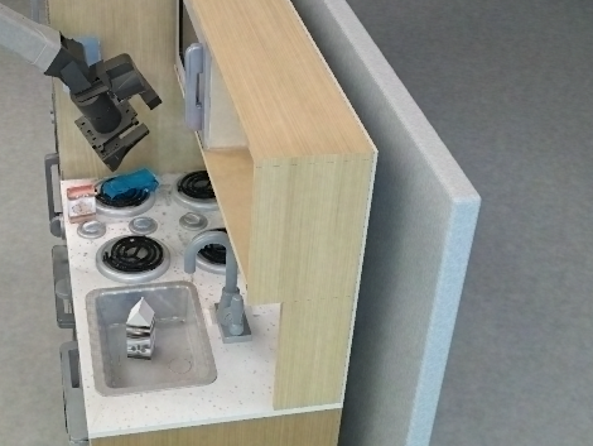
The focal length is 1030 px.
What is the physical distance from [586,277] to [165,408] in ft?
5.609

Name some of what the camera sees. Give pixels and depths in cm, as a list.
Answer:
- tap spout (230,265): 163.7 cm
- blue cloth (114,190): 195.1 cm
- microwave door (199,71): 164.7 cm

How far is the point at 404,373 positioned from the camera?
154.4cm

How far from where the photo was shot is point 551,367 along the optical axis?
2.600 metres

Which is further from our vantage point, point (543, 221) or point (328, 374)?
point (543, 221)

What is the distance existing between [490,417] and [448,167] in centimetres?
122.0

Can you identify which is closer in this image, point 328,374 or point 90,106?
point 328,374

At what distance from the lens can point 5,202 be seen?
3014 millimetres

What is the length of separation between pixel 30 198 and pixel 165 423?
1.669 metres

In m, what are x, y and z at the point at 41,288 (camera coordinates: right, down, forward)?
(-0.674, 0.173, 2.703)

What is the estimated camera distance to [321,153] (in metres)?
1.316

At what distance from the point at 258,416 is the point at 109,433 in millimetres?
224

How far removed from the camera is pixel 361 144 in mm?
1341

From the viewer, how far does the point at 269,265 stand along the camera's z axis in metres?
1.396

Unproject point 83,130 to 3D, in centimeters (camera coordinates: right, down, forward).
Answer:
(-38.3, -16.6, 185.3)

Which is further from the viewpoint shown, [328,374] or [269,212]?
[328,374]

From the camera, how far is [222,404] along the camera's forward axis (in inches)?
61.56

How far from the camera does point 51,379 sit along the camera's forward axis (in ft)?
7.971
